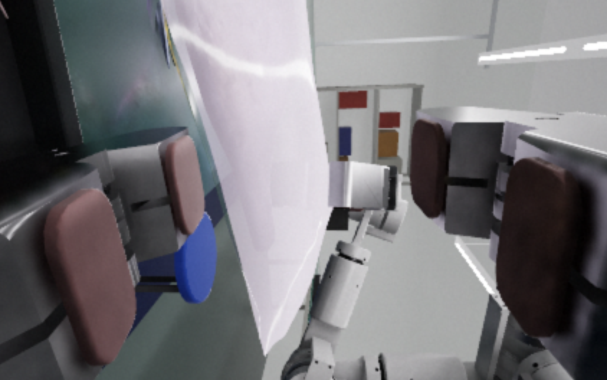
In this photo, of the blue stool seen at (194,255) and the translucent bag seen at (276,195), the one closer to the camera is the translucent bag.
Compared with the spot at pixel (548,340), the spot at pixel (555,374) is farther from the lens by 41.4cm.
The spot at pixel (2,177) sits 7.0cm from the camera.
